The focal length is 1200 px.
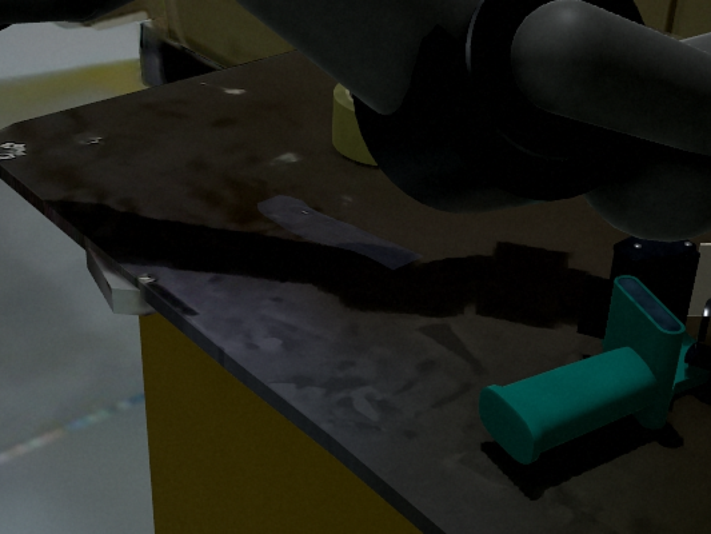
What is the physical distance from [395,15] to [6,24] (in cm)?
55.4

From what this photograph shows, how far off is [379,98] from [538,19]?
5.8cm

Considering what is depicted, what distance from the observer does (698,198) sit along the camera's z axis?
1.361 ft

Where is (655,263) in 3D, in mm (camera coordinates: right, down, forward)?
(196, -2, 781)

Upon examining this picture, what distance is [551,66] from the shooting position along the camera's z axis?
36.3 centimetres

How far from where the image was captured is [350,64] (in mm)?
385

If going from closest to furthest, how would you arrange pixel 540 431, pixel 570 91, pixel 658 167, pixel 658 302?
pixel 570 91
pixel 658 167
pixel 540 431
pixel 658 302

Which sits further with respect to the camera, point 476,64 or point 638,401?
point 638,401

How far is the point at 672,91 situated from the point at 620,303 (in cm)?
38.3

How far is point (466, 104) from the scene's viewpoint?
0.376m

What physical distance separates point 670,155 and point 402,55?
0.336 feet

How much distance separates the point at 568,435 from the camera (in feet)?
2.281

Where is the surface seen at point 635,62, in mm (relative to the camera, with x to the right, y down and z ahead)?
(86, -63, 369)

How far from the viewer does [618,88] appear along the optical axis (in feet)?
1.211

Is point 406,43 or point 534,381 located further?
point 534,381

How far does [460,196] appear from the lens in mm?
408

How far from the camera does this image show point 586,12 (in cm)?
36.5

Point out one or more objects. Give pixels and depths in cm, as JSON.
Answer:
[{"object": "clear tape strip", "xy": [320, 226], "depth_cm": 94.4}, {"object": "teal tape dispenser", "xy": [654, 275], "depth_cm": 78.7}]
